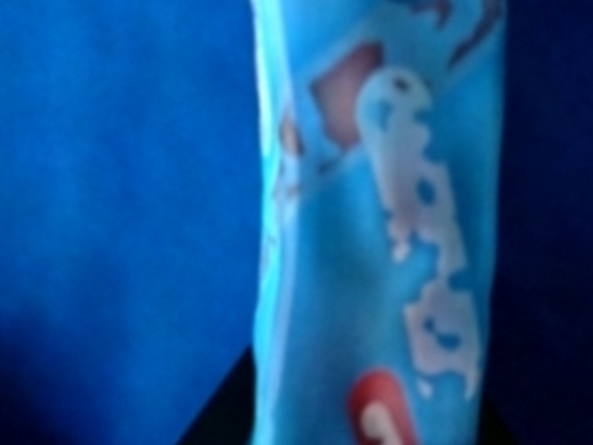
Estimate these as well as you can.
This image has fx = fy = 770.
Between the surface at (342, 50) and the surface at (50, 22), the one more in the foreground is the surface at (342, 50).
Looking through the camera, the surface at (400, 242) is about 4 in away.
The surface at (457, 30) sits 4 in from the camera.
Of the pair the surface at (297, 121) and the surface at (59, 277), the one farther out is the surface at (59, 277).
